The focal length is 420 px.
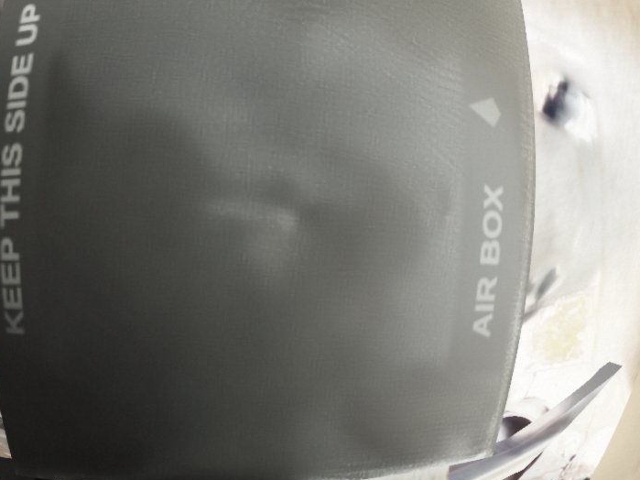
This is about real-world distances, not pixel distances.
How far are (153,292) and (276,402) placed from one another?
0.102 feet

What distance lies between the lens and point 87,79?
6.3 cm

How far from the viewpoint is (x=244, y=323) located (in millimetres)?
72

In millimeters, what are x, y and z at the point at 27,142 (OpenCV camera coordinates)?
(-52, -20, 61)

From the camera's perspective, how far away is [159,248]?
68 mm

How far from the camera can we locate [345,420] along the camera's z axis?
0.08 metres

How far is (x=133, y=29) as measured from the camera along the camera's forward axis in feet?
0.21

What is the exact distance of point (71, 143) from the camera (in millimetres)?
63

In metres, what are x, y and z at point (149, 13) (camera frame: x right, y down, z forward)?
(-0.030, -0.043, 0.066)

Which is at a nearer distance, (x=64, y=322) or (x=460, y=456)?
(x=64, y=322)

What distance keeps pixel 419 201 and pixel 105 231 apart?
0.06m

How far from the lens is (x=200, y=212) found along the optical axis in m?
0.07

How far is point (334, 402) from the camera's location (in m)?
0.08

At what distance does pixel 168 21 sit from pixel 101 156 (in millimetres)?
28

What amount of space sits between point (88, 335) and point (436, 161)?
0.07 m

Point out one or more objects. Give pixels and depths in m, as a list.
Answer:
- black air filter cover (268, 284): 0.073 m
